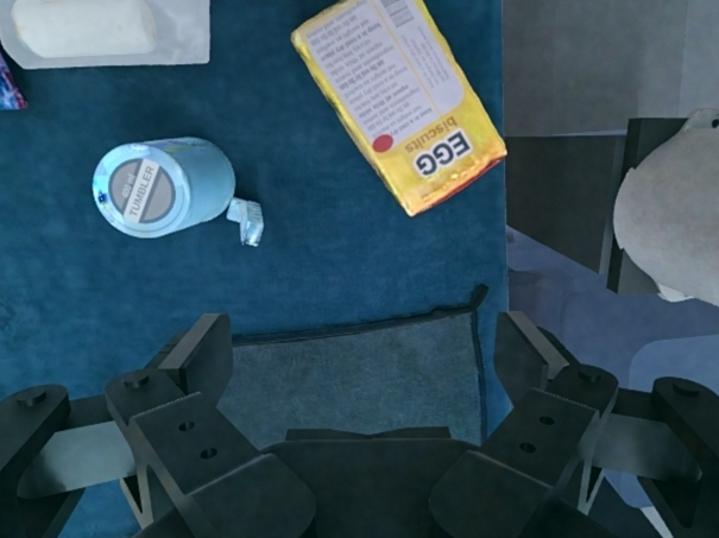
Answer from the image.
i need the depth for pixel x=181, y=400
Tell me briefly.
About 8.6 centimetres.
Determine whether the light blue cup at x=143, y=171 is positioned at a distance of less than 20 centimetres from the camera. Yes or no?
No.
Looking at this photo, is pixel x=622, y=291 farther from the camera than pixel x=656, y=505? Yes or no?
Yes.
